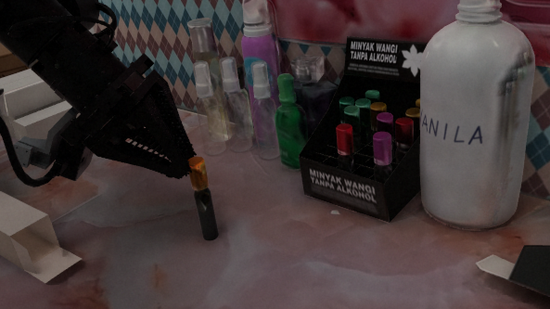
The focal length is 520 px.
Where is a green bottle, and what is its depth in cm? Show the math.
Location: (293, 113)
Edge pixels: (288, 103), (298, 169)
Span in pixels = √((298 - 288)² + (169 - 103)²) = 67 px
True span ≈ 8.1 cm
Depth = focal length · true span / span in pixels = 520 · 8.1 / 67 = 62.9 cm
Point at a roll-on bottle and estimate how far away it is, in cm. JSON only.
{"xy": [203, 214], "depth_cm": 49.5}
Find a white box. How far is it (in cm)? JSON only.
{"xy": [33, 231], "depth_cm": 55.5}
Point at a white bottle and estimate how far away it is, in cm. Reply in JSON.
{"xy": [463, 86], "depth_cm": 41.5}
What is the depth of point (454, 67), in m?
0.416
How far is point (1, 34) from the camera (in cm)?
40.8
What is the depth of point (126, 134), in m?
0.441
